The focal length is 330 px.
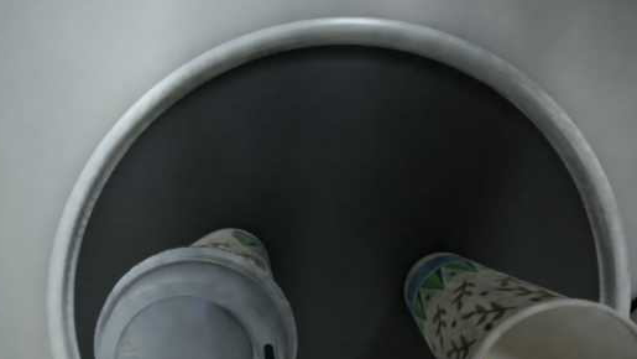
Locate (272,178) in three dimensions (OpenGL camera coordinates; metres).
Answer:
(-0.037, 0.000, -0.249)

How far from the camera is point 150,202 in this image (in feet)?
0.781

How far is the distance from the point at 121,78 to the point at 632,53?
1.342 ft

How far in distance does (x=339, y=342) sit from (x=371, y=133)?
17.0 centimetres

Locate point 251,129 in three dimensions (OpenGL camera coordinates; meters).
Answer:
(-0.052, 0.037, -0.244)

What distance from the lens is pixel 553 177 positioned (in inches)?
11.00

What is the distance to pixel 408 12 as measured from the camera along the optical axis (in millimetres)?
272

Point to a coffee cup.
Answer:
[583, 350]

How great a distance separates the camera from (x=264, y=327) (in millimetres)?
131

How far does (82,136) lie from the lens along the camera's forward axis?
0.245 meters

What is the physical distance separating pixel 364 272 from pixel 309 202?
0.236 feet

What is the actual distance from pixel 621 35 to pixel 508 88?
0.388 ft

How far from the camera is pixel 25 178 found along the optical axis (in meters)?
0.242

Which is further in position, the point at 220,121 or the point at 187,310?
the point at 220,121

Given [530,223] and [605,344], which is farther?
[530,223]

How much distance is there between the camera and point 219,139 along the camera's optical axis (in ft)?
0.790

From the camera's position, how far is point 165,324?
12.6 cm

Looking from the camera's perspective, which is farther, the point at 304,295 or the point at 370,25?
the point at 304,295
